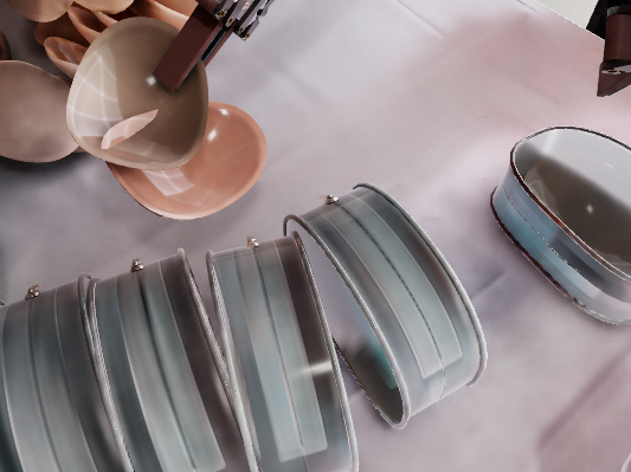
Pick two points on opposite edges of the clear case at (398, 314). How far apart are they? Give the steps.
Real span ≈ 15.2 cm
Edge pixels: (326, 195), (446, 394)
Apparent span = √((446 − 326)² + (394 − 195)²) = 232 px
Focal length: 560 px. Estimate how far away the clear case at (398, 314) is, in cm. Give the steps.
Distance = focal length × real span ÷ apparent span = 560 × 15.2 ÷ 232 = 36.7 cm
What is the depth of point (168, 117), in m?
0.433
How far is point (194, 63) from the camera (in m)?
0.429
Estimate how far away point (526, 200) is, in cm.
44.7
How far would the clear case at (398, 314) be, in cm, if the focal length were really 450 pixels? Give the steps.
Distance = focal length × real span ÷ apparent span = 450 × 15.2 ÷ 232 = 29.5 cm
